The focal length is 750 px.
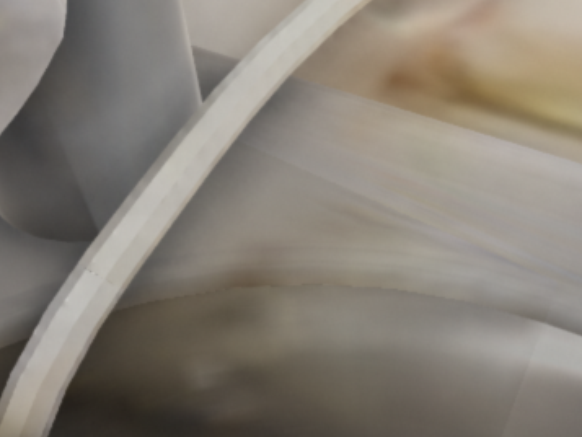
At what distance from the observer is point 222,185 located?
4.76 inches

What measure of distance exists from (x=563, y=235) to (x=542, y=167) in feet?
0.039

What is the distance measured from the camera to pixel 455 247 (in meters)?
0.110

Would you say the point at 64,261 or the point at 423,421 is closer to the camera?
the point at 64,261

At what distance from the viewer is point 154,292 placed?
4.43 inches

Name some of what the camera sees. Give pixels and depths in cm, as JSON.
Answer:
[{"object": "hose", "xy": [242, 95], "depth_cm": 10.7}]

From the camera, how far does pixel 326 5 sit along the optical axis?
118mm

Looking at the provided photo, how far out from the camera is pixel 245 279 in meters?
0.113

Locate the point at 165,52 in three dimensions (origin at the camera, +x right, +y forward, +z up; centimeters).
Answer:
(-1.5, 10.0, 2.2)

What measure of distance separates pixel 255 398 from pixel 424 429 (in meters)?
0.032

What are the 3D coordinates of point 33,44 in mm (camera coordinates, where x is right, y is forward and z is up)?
(-21, 67, 15)

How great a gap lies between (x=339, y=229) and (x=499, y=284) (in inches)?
1.00

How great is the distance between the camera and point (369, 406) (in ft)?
0.452

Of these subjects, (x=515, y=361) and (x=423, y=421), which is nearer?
(x=515, y=361)

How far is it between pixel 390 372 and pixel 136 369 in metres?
0.041

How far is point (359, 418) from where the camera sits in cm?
14.1

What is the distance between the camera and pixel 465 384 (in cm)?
12.5
